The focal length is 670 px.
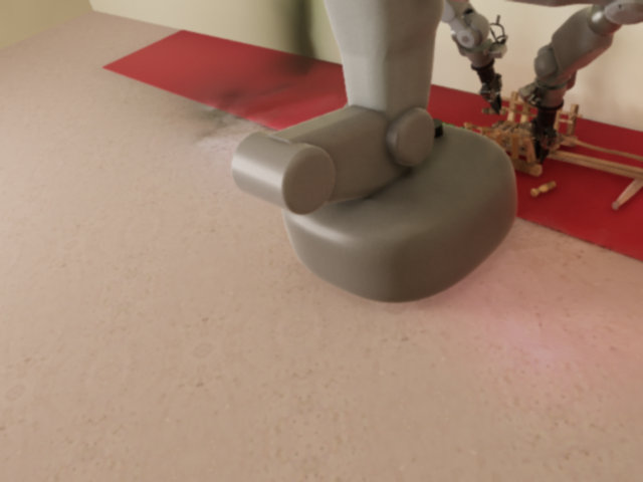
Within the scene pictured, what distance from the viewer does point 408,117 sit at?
5.134 feet

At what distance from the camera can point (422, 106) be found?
5.305 feet

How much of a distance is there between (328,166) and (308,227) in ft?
0.847

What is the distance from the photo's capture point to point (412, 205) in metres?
1.565

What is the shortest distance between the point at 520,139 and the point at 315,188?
83.2cm

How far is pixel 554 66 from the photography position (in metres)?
1.643

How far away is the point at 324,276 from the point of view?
5.645 ft

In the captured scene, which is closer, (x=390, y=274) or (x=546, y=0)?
(x=546, y=0)

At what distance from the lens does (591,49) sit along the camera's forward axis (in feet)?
4.825

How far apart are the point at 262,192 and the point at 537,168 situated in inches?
36.73

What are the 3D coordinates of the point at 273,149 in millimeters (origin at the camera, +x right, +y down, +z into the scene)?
(-100, -193, 1419)

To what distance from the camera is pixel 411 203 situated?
157.2 cm

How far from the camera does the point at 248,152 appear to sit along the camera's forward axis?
145.6 cm

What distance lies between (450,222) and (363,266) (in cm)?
22.5

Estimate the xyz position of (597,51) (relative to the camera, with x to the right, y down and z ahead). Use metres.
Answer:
(0.609, -0.418, 1.488)

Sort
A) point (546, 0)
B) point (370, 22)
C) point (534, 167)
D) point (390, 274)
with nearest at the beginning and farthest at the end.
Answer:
1. point (546, 0)
2. point (370, 22)
3. point (390, 274)
4. point (534, 167)

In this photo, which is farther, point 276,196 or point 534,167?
point 534,167
